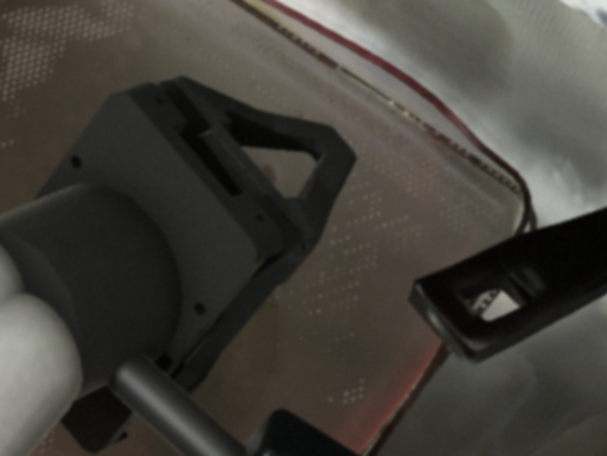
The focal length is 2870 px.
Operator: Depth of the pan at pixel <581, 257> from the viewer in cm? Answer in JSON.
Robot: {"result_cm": 92.9}
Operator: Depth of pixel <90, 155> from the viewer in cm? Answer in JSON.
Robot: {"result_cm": 82.7}
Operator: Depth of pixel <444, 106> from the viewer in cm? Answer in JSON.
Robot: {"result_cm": 118.6}
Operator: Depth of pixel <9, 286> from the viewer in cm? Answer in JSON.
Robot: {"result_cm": 78.6}
